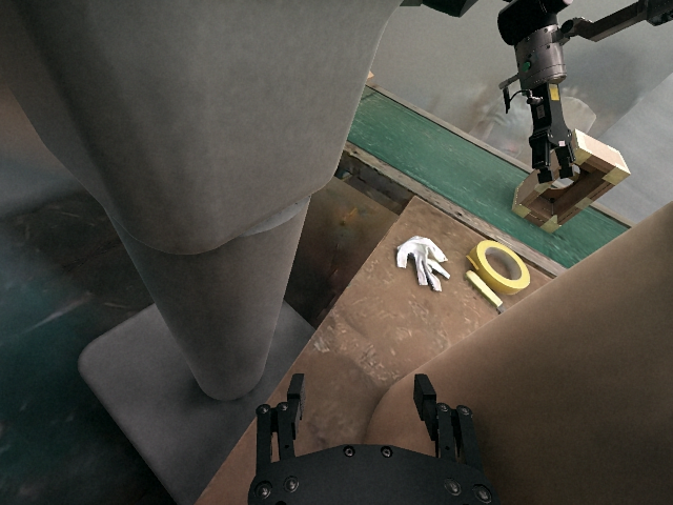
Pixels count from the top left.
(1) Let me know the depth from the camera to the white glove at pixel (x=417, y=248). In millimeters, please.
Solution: 475 mm
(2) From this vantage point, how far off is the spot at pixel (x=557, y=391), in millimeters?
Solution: 102 mm
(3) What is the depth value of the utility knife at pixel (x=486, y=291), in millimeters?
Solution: 465 mm
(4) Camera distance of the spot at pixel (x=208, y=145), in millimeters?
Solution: 114 mm
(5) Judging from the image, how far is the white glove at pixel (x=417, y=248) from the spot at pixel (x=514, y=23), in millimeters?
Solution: 379 mm
